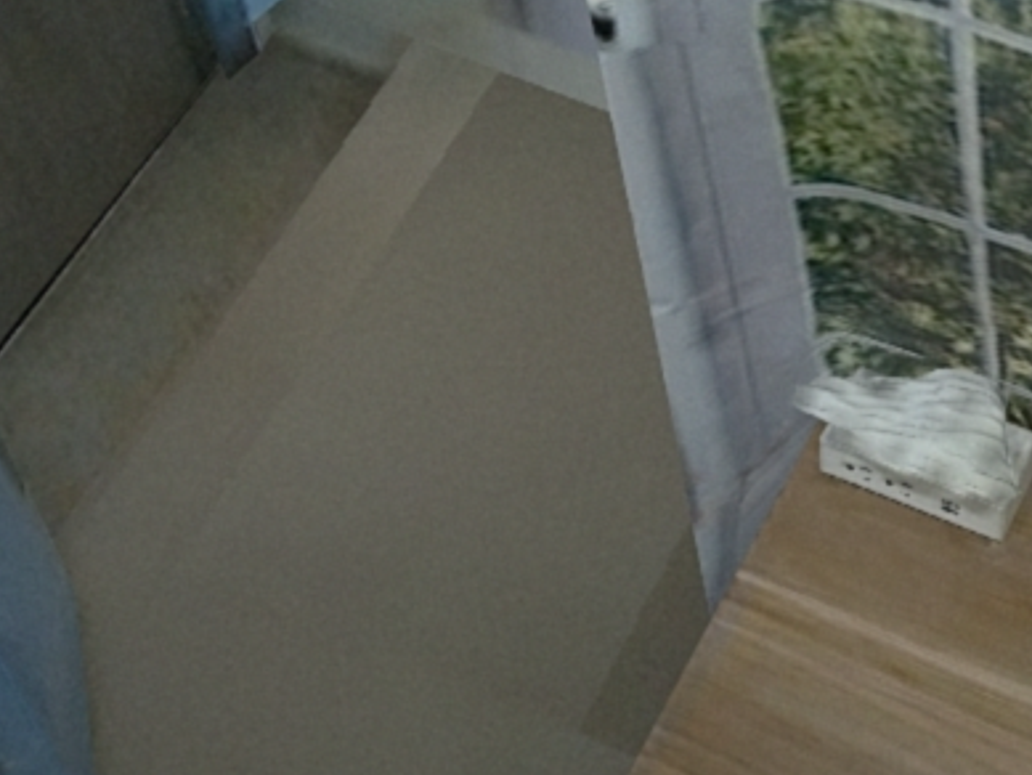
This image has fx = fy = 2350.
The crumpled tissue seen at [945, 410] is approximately 0.07 metres in width.
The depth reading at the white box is 1.63 metres.
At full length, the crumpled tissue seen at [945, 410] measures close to 0.15 metres.
